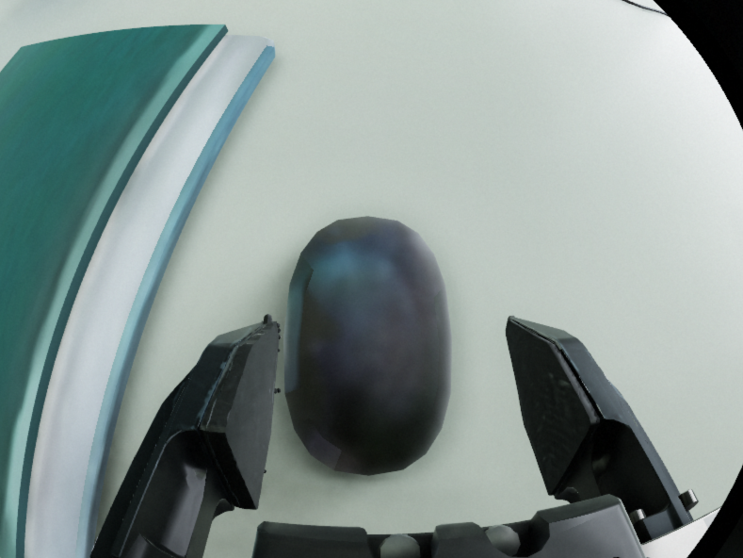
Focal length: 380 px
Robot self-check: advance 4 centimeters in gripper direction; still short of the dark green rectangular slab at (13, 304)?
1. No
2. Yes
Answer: 1
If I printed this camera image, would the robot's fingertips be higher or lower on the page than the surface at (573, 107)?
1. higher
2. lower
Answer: 2
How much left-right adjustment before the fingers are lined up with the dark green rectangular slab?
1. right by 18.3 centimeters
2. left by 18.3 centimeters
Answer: 2
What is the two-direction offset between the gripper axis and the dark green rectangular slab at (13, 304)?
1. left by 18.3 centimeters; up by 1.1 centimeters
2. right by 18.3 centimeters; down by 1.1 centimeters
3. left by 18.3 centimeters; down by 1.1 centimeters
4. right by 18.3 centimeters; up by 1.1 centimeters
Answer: 3
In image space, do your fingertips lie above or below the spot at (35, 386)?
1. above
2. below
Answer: 1
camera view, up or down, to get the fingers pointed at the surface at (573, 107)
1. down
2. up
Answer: 2
